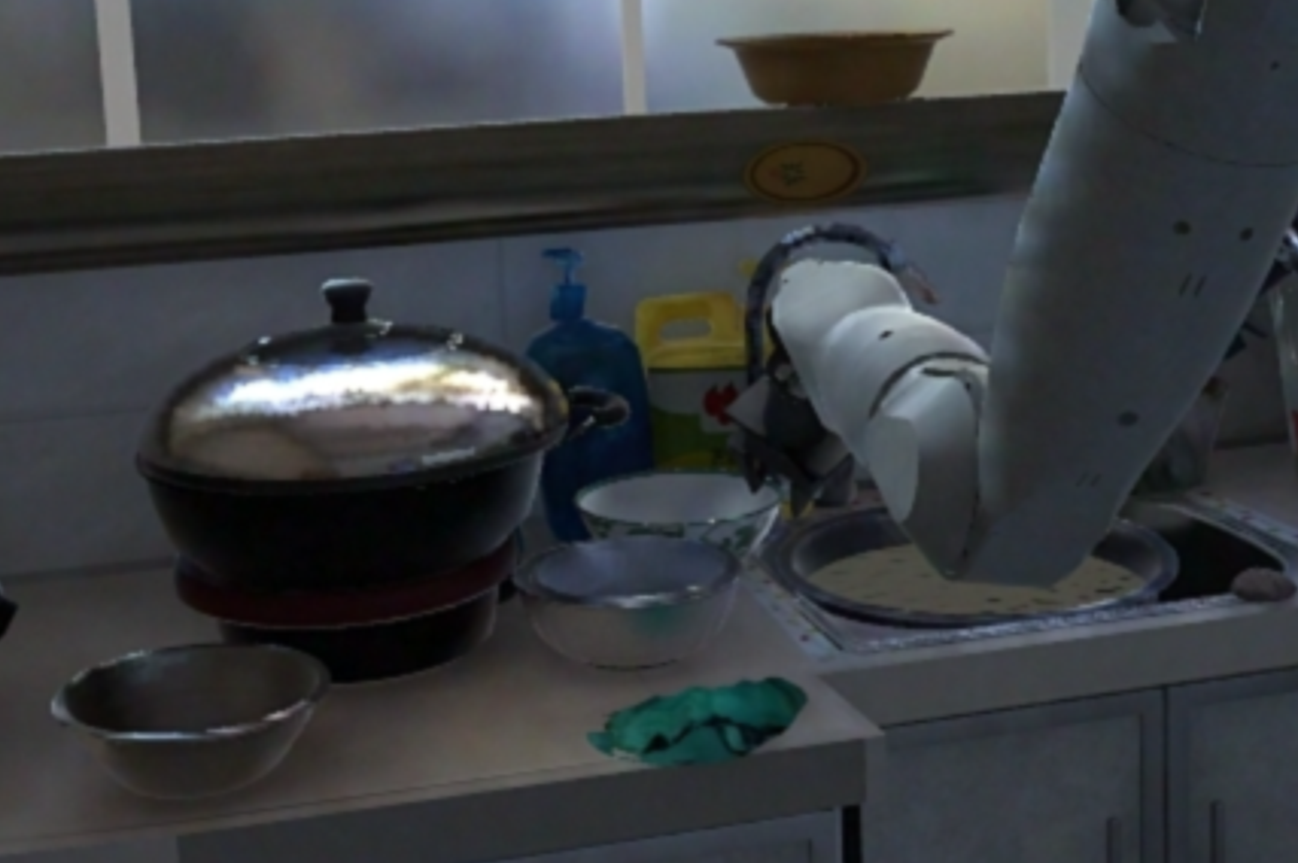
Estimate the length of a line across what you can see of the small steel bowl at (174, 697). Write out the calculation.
Actual size ≈ 15.7 cm
Opposite edges: (76, 737), (316, 703)
Size in pixels = √((316 - 76)² + (737 - 703)²) = 242 px
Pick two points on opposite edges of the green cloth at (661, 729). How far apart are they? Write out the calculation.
Actual size ≈ 15.3 cm
Opposite edges: (587, 738), (799, 713)
Size in pixels = √((799 - 587)² + (738 - 713)²) = 213 px
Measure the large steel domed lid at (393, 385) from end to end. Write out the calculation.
Actual size ≈ 30.1 cm
Opposite edges: (170, 385), (555, 385)
Size in pixels = 555 - 170 = 385 px
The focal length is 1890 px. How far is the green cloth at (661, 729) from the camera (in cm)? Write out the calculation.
Distance from the camera = focal length · actual size / size in pixels = 1890 · 15.3 / 213 = 135.8 cm
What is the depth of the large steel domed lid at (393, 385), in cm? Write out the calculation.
Distance from the camera = focal length · actual size / size in pixels = 1890 · 30.1 / 385 = 147.8 cm
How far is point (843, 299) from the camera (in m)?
1.335
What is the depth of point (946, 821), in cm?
149.5
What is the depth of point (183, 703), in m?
1.362
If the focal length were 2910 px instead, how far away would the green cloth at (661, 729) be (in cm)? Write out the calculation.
Distance from the camera = focal length · actual size / size in pixels = 2910 · 15.3 / 213 = 209.0 cm
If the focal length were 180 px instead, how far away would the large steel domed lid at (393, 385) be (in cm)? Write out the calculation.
Distance from the camera = focal length · actual size / size in pixels = 180 · 30.1 / 385 = 14.1 cm
